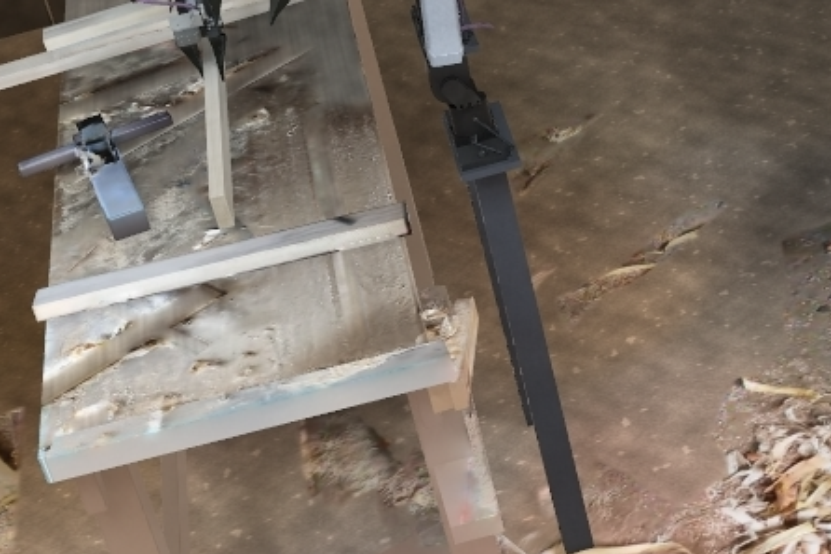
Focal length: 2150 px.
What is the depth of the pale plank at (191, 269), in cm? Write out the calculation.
True size ≈ 58.2 cm
Edges: (32, 308), (409, 217)
Apparent size = √((409 − 32)² + (308 − 217)²) = 388 px
Depth = focal length × true size / apparent size = 2150 × 58.2 / 388 = 322.5 cm
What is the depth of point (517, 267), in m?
3.524
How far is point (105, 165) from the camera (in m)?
3.552
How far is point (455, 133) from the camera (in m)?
3.409
